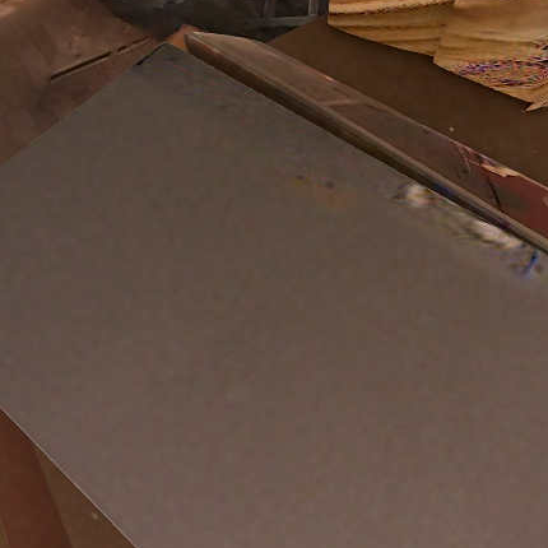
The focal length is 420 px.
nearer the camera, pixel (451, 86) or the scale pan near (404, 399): the scale pan near (404, 399)
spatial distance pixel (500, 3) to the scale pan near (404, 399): 34.0 cm
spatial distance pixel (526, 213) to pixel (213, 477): 24.6 cm
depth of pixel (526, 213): 27.8 cm
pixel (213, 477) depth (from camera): 20.1 cm
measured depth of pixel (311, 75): 35.1 cm
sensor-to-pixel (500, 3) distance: 32.3 cm
